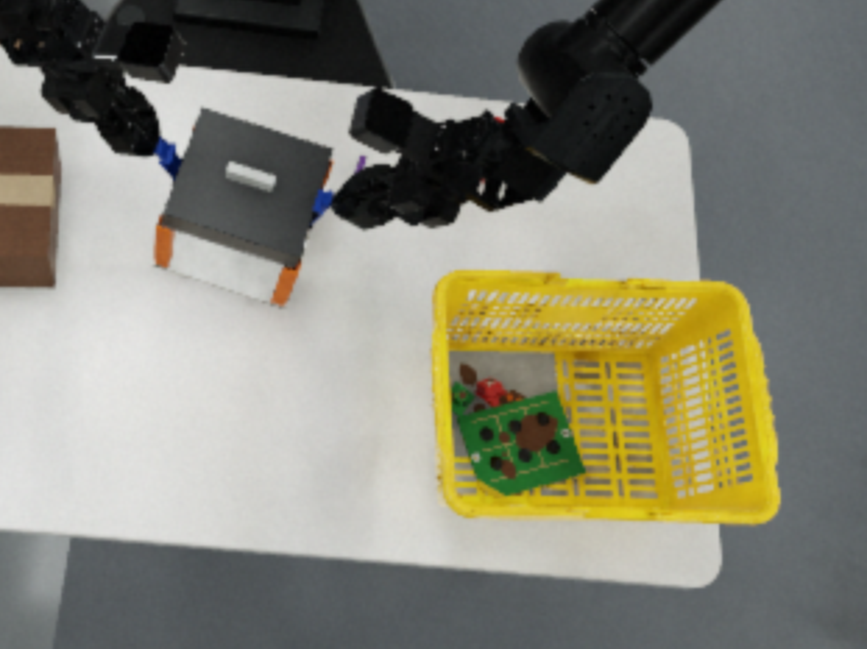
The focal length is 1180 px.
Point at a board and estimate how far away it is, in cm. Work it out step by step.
Location: (542, 455)
Edges: (509, 404), (532, 486)
Size in the image = √((532 - 509)² + (486 - 404)²) = 85 px
Real size ≈ 9.6 cm
Distance from the camera = focal length × real size / size in the image = 1180 × 9.6 / 85 = 133.3 cm
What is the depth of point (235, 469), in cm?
134.6
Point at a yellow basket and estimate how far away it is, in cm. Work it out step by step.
Location: (731, 502)
Edges: (432, 394), (772, 399)
Size in the image = √((772 - 432)² + (399 - 394)²) = 340 px
Real size ≈ 36.5 cm
Distance from the camera = focal length × real size / size in the image = 1180 × 36.5 / 340 = 126.7 cm
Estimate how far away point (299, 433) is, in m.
1.369
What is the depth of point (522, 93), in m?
2.350
